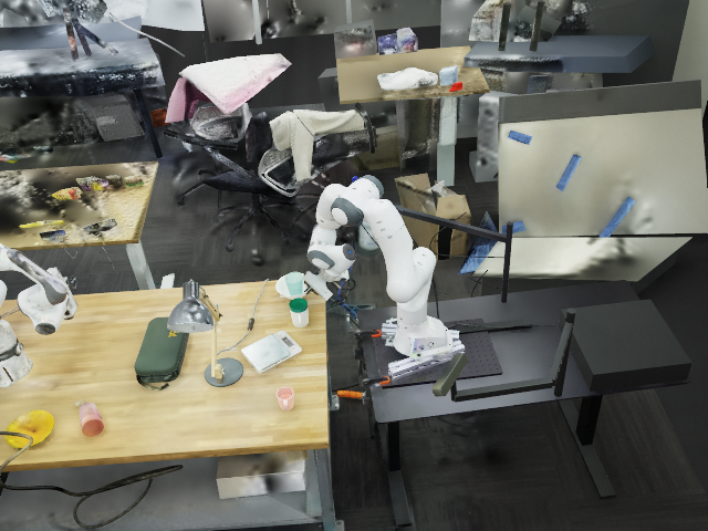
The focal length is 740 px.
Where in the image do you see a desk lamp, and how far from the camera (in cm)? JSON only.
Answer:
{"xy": [196, 305], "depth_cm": 240.9}

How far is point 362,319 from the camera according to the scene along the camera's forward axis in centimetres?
302.5

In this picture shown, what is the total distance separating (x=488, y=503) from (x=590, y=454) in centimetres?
50.9

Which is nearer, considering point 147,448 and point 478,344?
point 147,448

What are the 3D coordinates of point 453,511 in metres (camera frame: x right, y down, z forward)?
(0.417, 1.038, 3.116)

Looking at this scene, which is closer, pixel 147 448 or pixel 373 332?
pixel 147 448

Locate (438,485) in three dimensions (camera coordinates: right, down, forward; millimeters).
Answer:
(369, 958, 3223)

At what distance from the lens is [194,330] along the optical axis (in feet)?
8.24

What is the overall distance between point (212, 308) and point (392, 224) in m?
0.73

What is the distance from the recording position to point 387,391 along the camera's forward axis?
8.890 ft

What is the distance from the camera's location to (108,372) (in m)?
2.87

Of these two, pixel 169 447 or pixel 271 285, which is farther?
pixel 271 285

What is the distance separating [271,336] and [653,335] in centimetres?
144.7

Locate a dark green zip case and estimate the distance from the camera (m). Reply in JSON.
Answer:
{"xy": [151, 368], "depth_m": 2.768}

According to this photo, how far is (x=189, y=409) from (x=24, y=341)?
33.76 inches

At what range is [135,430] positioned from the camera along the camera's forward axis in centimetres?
263.1

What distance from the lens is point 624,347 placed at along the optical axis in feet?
8.81

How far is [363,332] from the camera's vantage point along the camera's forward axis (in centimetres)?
290.6

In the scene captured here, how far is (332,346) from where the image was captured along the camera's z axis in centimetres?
394.1

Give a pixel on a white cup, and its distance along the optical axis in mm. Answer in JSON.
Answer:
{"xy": [298, 311], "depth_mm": 2949}
